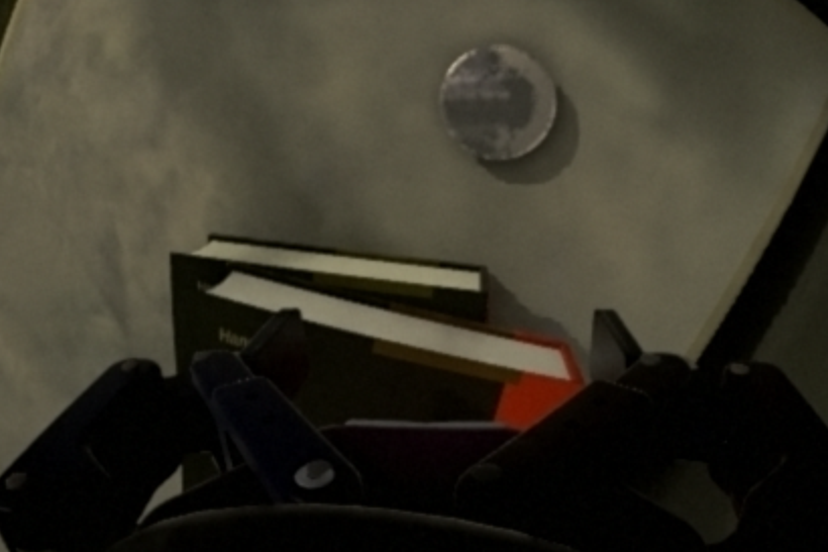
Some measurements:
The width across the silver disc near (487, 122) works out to 6.3 cm.
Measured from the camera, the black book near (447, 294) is 24.0 cm away.
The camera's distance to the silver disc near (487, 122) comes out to 29.1 cm.
